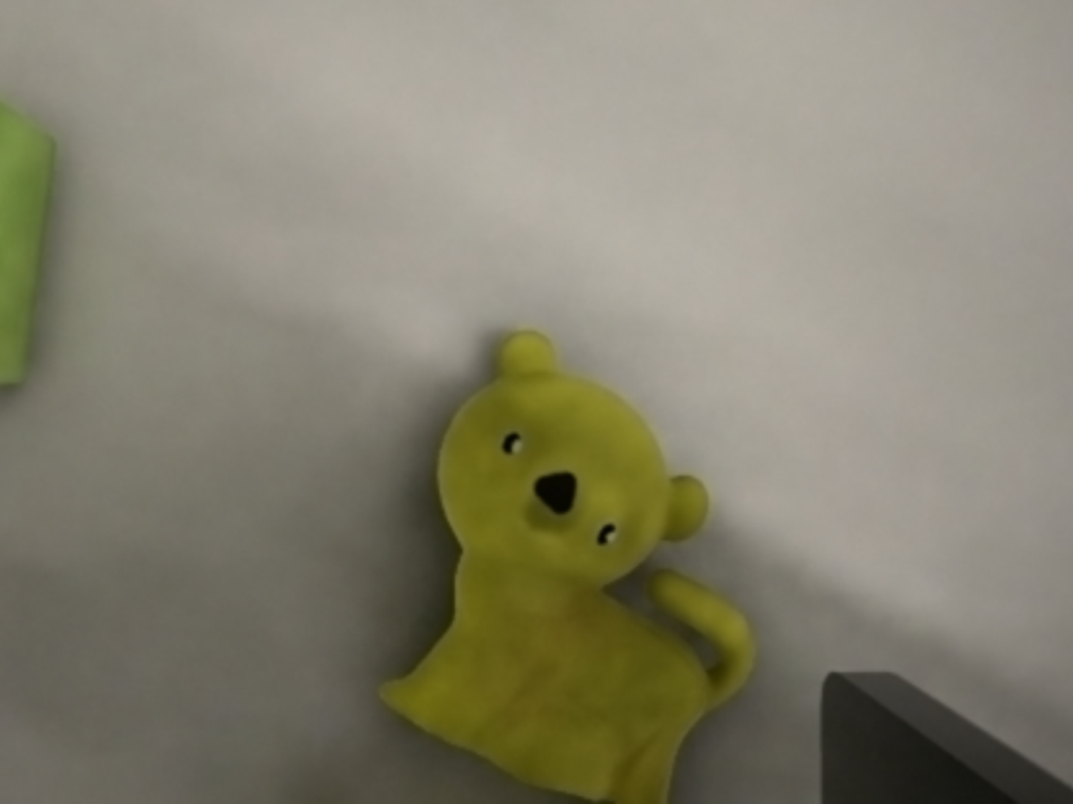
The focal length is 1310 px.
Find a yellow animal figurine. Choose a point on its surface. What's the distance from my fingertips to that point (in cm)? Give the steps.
Where the fingertips would meet: at (339, 744), depth ≈ 12.7 cm
Yellow animal figurine: at (539, 673), depth ≈ 25.3 cm
Forward = object depth − fingertip depth = 25.3 − 12.7 = 12.6 cm
Right of the fingertips ≈ 3.6 cm
Down from the fingertips ≈ 2.5 cm
Straight-line distance = √(forward² + right² + down²) = √(12.6² + 3.6² + 2.5²) = 13.3 cm
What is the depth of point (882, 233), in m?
0.286
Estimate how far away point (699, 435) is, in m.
0.286
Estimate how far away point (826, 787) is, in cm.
11.3
